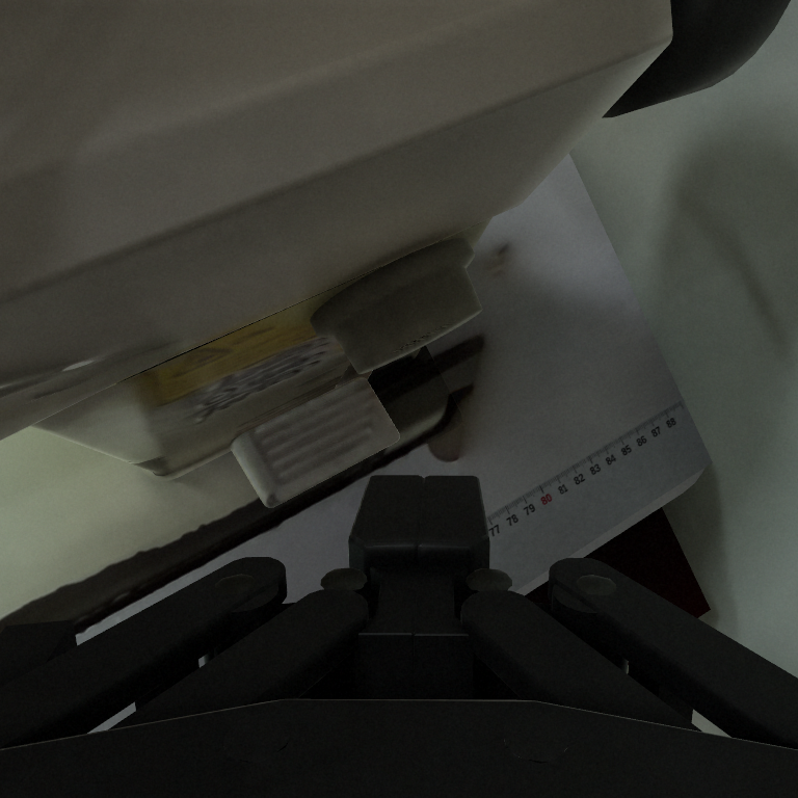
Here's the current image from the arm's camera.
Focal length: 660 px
Is it the stitch length dial or the reverse lever that's farther from the camera? The reverse lever.
open gripper how much for the stitch length dial? 3.8 centimetres.
